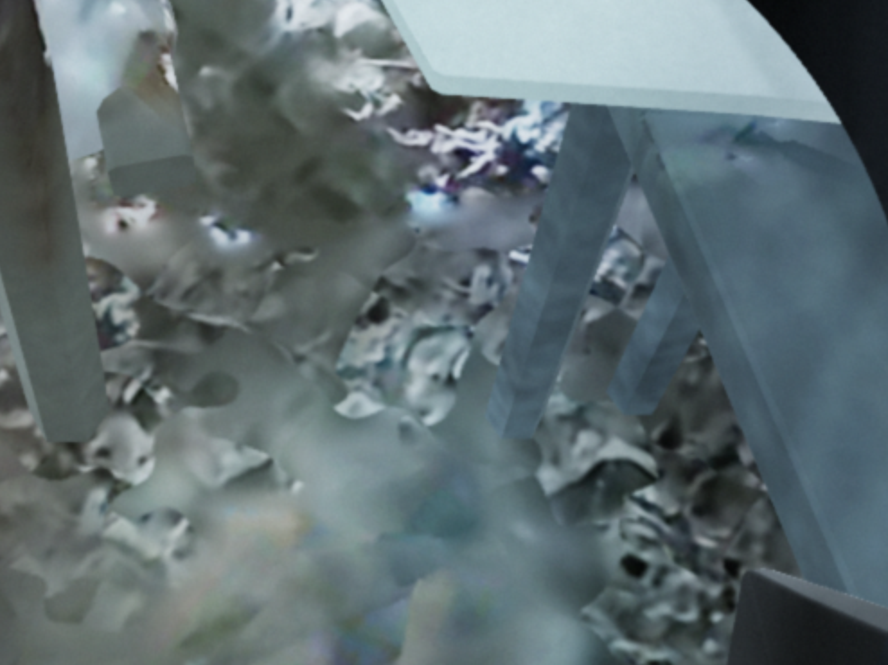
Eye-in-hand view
(1) Along the approach direction, how far is the point at column 507, row 29 past the fingertips? Tell me briefly.
Solution: About 43.2cm along the axis.
(2) How far the fingers are from the point at column 417, row 27? Tell me briefly.
Solution: Roughly 43.6cm.
(3) How far is the point at column 507, row 29 laterally from where the fingertips are? Tell me briefly.
Solution: 8.5cm right or so.
(4) Please estimate how far the point at column 455, row 88 lies ahead of the gripper tips along its pointing axis. Tell me briefly.
Solution: 41.7cm along the approach axis.
(5) how much to nudge the hand left or right for the point at column 455, row 88
Tell me briefly.
Solution: 6.2cm right.
